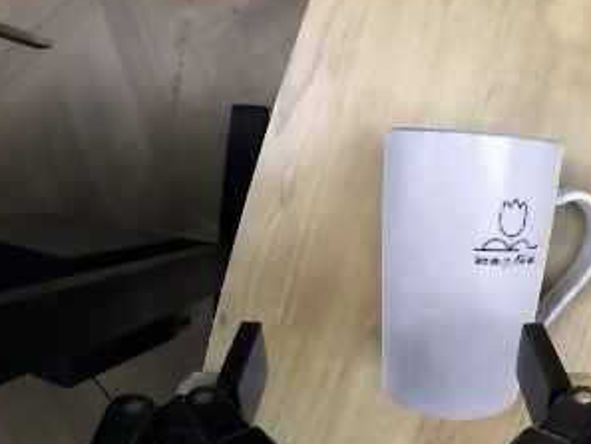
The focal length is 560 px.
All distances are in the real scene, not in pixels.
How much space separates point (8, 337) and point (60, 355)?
3.32 inches

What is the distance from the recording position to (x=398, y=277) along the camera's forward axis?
23.9 cm

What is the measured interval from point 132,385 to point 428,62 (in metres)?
1.090

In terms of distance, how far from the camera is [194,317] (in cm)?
112.0

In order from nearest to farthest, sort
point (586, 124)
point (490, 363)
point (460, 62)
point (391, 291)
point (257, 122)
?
1. point (490, 363)
2. point (391, 291)
3. point (586, 124)
4. point (460, 62)
5. point (257, 122)

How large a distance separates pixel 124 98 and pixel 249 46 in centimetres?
30.6

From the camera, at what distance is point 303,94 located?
31.8cm

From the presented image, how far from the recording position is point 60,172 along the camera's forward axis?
1218 millimetres

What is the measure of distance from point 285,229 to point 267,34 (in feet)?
2.643

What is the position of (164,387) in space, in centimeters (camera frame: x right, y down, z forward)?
(-29.0, 35.3, 115.5)

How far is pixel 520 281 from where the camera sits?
221 millimetres

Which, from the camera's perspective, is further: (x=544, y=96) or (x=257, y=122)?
(x=257, y=122)

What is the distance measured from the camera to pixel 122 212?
3.820 ft

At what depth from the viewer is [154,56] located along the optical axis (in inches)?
44.31

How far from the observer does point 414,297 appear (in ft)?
0.761

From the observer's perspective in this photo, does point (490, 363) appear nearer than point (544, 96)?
Yes

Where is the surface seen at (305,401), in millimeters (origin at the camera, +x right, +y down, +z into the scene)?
(4, 108, 327)

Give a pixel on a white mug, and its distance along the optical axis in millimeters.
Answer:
[434,247], 223 millimeters
